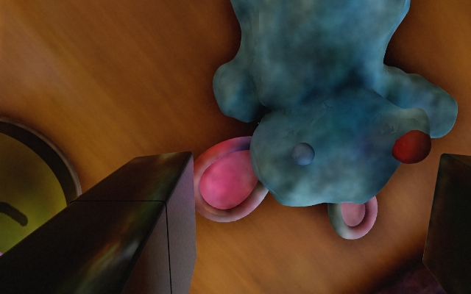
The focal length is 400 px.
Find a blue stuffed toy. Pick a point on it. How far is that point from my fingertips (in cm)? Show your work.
Where the fingertips would meet: pixel (310, 200), depth ≈ 8.5 cm
Blue stuffed toy: pixel (330, 115), depth ≈ 7.8 cm
Ahead = object depth − fingertip depth = 7.8 − 8.5 = -0.7 cm
Right of the fingertips ≈ 0.2 cm
Down from the fingertips ≈ -1.7 cm
Straight-line distance = √(ahead² + right² + down²) = √((-0.7)² + 0.2² + (-1.7)²) = 1.8 cm
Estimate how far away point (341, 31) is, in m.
0.07
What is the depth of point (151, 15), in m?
0.10
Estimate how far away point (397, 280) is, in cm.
11.5
